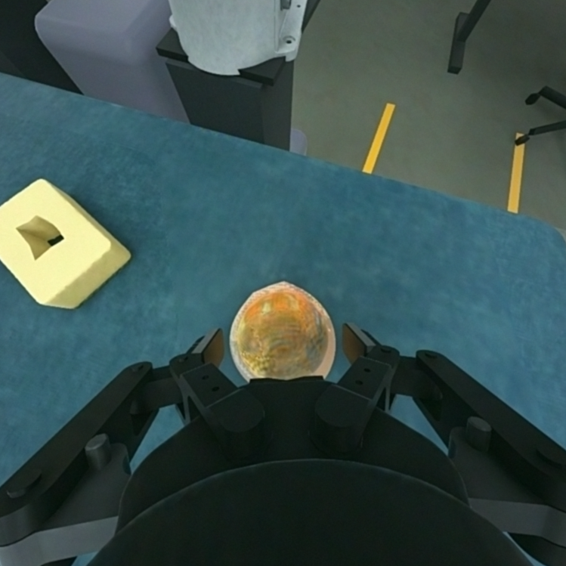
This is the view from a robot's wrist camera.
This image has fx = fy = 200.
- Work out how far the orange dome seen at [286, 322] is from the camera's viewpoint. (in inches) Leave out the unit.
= 5.0
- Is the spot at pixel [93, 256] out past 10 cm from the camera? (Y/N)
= Y.
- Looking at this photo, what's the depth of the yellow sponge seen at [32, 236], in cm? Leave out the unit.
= 18.5
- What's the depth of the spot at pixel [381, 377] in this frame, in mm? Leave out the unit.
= 74
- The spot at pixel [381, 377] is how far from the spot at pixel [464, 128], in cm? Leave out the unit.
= 185.8
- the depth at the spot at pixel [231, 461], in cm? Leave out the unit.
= 5.1
